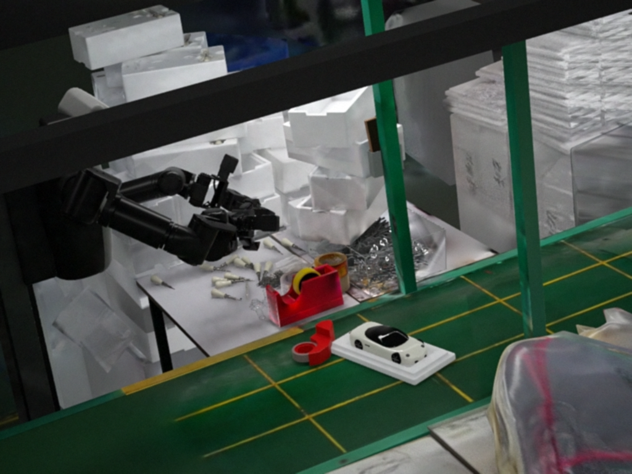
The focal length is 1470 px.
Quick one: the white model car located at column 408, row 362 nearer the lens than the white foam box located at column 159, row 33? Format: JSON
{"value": true}
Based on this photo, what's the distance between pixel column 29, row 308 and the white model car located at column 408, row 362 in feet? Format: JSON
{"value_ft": 3.3}
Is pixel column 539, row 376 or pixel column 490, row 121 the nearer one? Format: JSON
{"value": "pixel column 539, row 376"}
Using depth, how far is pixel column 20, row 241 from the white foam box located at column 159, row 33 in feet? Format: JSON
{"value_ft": 3.9}
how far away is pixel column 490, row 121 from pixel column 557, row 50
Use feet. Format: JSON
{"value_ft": 1.5}
